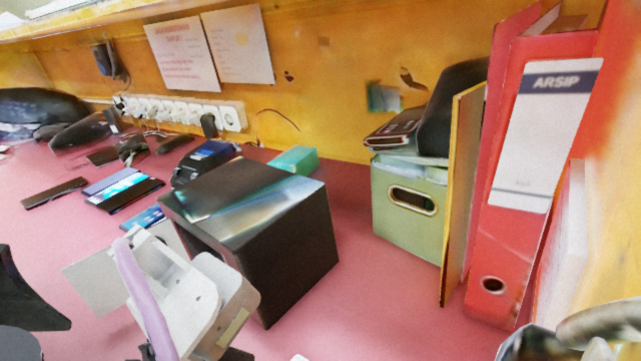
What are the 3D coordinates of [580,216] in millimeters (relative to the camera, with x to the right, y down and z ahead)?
(219, 30, 265)

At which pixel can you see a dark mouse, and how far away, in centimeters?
(177, 144), 111.3 centimeters

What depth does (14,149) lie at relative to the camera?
1.42 metres

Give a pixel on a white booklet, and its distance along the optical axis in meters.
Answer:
[564,232], 0.272 meters

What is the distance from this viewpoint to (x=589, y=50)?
24.9 cm

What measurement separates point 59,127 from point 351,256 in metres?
1.62

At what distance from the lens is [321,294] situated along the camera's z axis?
1.596 ft

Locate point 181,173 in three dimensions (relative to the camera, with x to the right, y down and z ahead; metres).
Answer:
(-0.365, -0.017, 0.829)

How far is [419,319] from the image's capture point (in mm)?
426

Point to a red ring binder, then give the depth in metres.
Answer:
(516, 197), 0.322 metres

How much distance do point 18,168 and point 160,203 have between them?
3.746 ft

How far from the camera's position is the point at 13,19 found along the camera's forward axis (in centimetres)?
85.5

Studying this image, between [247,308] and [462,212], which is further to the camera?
[462,212]

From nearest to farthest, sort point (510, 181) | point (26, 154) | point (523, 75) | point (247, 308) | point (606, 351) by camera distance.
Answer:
point (606, 351) < point (247, 308) < point (523, 75) < point (510, 181) < point (26, 154)

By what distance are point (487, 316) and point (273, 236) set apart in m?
0.29

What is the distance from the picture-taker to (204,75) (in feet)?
3.26

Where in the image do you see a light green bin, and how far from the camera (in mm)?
(403, 232), 524 mm

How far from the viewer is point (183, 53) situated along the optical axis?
99.7 centimetres

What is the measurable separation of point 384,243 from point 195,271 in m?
0.44

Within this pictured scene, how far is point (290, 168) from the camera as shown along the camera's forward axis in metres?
0.75

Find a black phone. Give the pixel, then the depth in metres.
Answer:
(75,183), 0.959 metres

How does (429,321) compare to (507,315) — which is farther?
(429,321)
